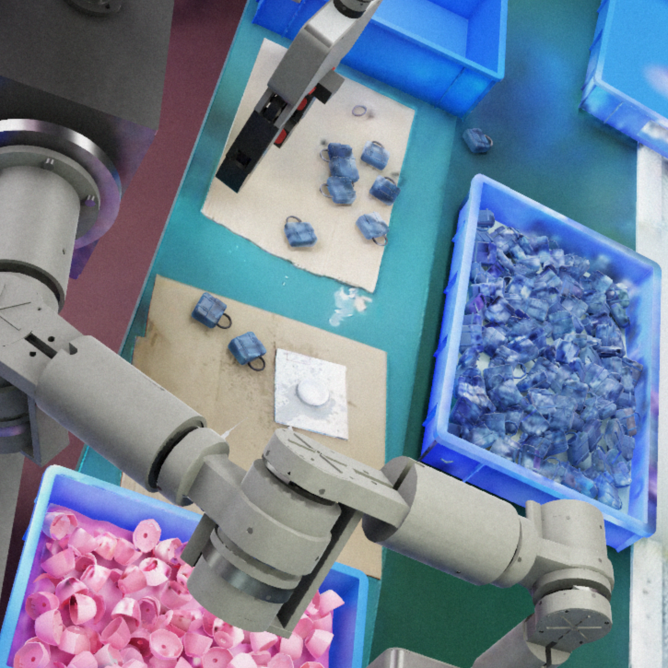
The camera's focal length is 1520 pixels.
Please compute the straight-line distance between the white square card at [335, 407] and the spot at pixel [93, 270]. about 3.5 feet
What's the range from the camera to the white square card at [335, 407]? about 6.6 feet
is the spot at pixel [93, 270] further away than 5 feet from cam yes
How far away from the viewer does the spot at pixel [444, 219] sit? about 7.8 feet
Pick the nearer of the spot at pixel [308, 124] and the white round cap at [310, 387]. the white round cap at [310, 387]
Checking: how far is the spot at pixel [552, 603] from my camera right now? about 4.1 feet
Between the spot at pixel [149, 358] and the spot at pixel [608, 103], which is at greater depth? the spot at pixel [608, 103]
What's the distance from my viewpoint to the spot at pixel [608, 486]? about 6.9 feet
